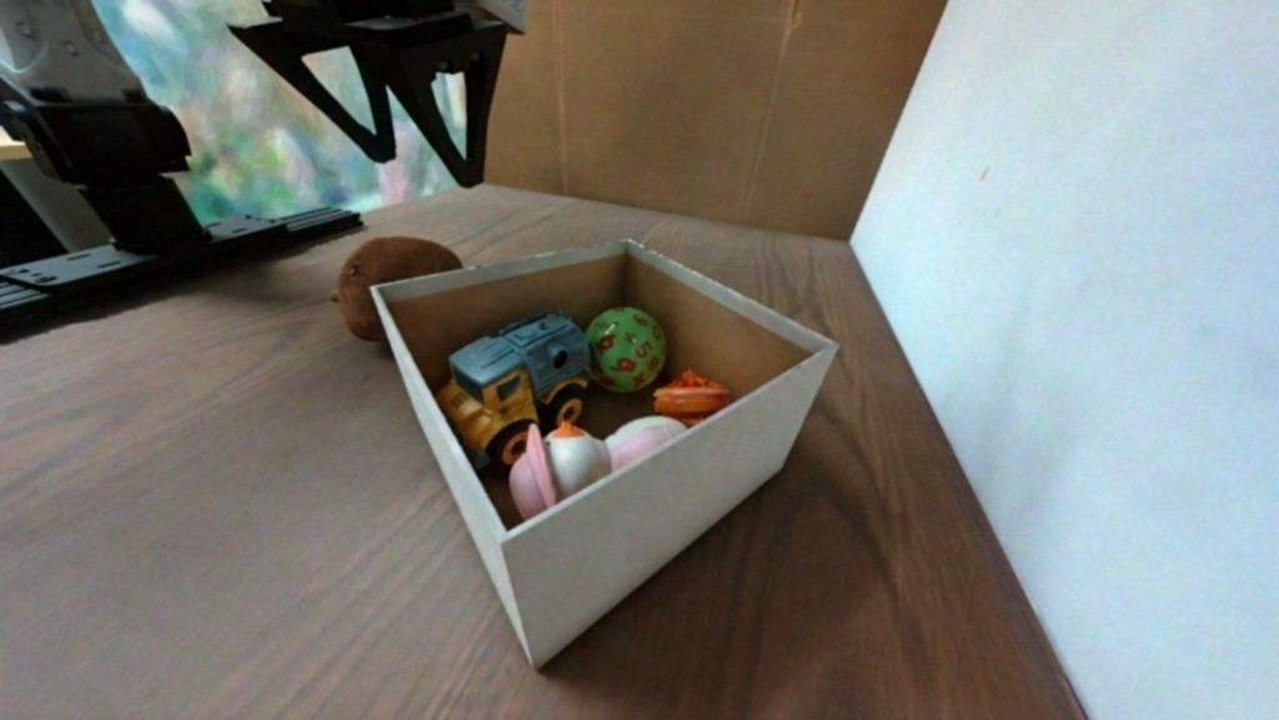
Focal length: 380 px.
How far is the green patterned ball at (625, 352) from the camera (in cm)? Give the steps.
Physical size ≈ 6.2 cm
Opposite edges: (623, 307), (627, 390)
Apparent size = √((627 − 623)² + (390 − 307)²) = 83 px
Distance from the camera = focal length × physical size / apparent size = 380 × 6.2 / 83 = 28.4 cm
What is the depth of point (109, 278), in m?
0.342
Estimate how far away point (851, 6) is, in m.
0.538
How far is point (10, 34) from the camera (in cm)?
25.7
